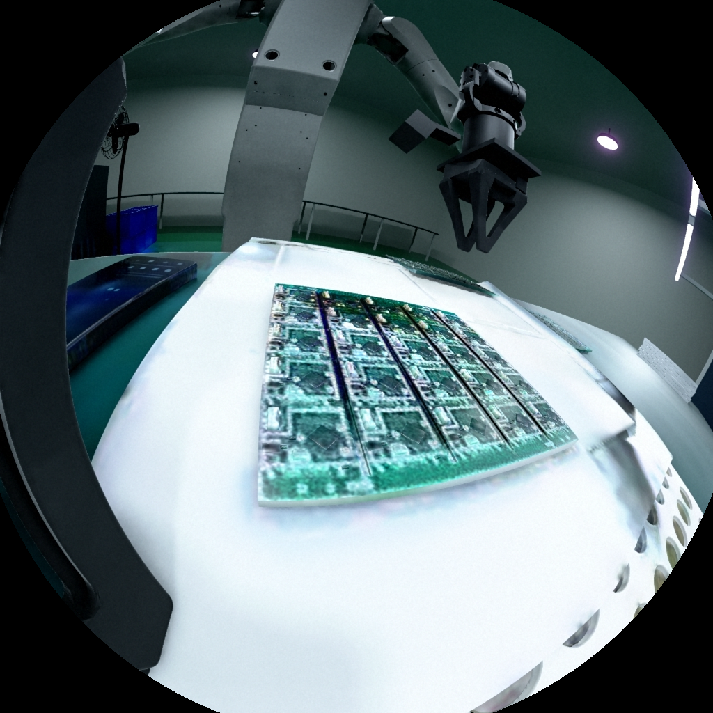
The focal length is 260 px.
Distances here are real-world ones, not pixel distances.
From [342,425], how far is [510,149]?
260 mm

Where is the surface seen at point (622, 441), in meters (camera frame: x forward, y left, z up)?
(0.090, -0.153, -0.049)

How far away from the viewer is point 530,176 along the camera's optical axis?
7.01 inches

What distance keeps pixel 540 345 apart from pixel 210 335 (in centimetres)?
22.4

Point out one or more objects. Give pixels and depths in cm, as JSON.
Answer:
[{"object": "black phone", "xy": [92, 310], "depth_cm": 8.3}, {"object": "green circuit board panel", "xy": [427, 381], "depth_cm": 8.7}]

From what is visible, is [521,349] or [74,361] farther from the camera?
[521,349]

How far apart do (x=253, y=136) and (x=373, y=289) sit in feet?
1.735

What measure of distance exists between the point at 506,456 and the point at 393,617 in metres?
0.053

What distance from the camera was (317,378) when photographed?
7.4 centimetres

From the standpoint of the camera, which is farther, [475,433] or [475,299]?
[475,299]

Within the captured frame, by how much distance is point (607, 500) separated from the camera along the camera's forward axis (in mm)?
55

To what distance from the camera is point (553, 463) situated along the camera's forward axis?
2.72 inches

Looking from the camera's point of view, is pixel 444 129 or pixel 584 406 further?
pixel 444 129

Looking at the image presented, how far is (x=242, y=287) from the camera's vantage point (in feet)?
0.410

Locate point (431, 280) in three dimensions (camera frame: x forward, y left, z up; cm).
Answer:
(25.0, -7.5, 7.6)

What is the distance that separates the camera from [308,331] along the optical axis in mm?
96

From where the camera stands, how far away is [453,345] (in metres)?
0.119

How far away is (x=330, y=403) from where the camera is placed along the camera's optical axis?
0.068 metres
